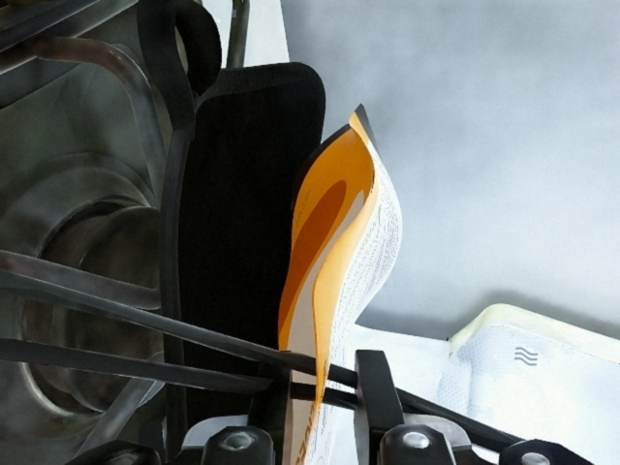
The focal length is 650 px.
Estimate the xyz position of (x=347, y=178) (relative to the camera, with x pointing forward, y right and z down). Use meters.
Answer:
(0.235, 0.013, -0.019)

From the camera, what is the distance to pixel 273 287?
11.63 inches

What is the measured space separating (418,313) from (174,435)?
0.333 m

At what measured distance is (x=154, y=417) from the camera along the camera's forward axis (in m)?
0.317

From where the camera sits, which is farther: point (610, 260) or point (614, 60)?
point (610, 260)

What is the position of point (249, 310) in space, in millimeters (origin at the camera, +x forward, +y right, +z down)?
(271, -25, 32)

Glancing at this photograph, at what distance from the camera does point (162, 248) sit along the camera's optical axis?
0.173 meters

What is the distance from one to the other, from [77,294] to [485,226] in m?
0.357

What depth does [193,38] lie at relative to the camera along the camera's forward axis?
0.154 m

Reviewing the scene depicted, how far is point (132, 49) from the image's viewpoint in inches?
11.45

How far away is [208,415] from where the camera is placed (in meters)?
0.222

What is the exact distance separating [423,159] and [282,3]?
132mm

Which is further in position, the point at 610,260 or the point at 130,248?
the point at 610,260

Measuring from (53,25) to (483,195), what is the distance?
288 millimetres

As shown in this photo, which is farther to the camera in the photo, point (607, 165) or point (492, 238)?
point (492, 238)

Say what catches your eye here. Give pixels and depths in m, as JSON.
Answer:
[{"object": "grate", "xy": [139, 99], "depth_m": 0.202}]

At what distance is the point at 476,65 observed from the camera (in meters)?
0.376

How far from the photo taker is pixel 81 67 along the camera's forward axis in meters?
0.261
